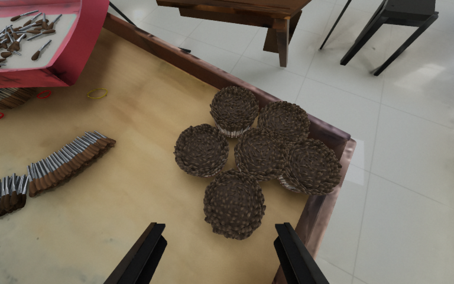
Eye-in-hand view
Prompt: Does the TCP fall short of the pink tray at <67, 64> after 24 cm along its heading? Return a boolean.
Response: False

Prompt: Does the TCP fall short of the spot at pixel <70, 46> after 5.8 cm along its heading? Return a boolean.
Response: True

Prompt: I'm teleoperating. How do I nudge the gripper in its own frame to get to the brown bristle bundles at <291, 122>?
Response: 9.8 cm right, 8.7 cm up and 8.5 cm forward.

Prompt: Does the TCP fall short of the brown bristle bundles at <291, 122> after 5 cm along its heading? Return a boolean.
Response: True

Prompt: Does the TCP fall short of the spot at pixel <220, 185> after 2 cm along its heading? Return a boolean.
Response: True

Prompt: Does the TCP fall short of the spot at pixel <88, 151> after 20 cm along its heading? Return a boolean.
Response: False

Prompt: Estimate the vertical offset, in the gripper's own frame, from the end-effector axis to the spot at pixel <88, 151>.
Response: 4.0 cm up.

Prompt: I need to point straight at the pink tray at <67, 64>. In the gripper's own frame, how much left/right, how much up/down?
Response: 23.2 cm left and 17.0 cm up.

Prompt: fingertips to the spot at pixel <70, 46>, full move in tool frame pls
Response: 22.9 cm left, 19.7 cm up and 11.7 cm forward.

